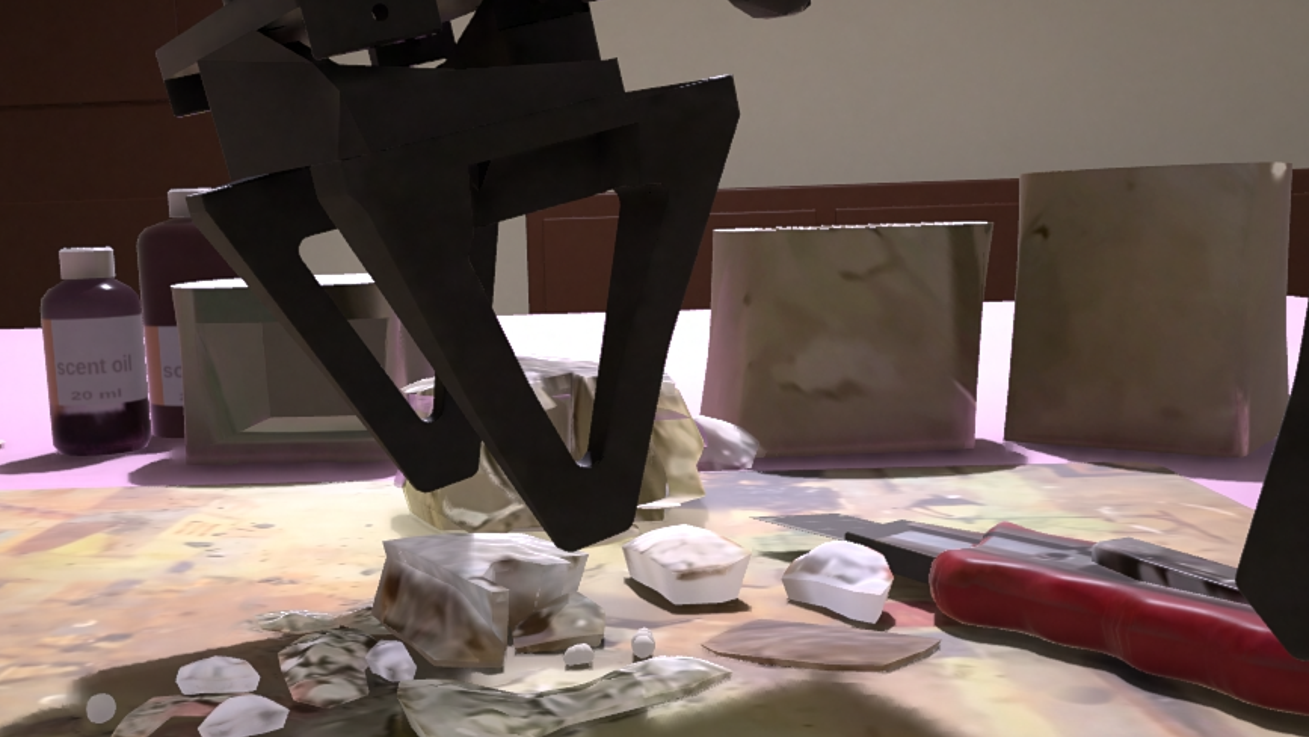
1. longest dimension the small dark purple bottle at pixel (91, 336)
6.4 cm
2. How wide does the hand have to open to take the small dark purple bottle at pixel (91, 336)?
3.5 cm
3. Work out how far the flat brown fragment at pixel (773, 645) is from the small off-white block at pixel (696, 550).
4.2 cm
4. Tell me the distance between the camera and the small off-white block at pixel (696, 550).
28.7 cm
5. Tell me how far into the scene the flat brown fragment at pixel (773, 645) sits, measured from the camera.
24.9 cm
